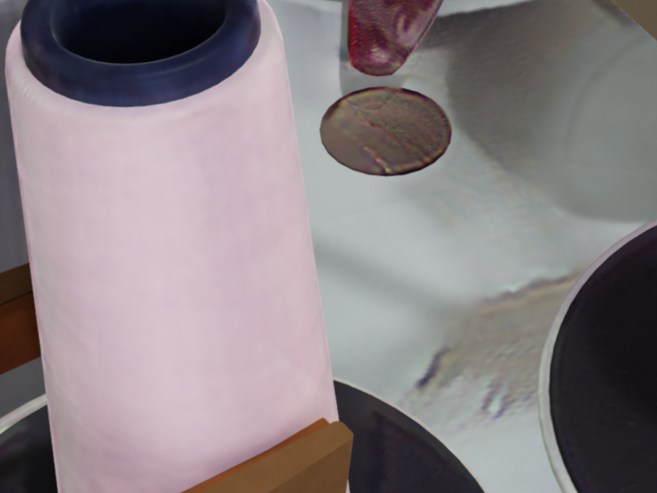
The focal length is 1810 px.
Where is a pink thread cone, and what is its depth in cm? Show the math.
Position in the image: (186, 364)
Edge pixels: (27, 244), (307, 209)
Apparent span = sqrt((307 - 27)**2 + (244 - 209)**2) = 282 px
Actual span ~ 4.1 cm
Depth = focal length * actual span / apparent span = 1810 * 4.1 / 282 = 26.3 cm
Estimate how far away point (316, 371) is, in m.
0.28
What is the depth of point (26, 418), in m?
0.36
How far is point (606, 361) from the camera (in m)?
0.37
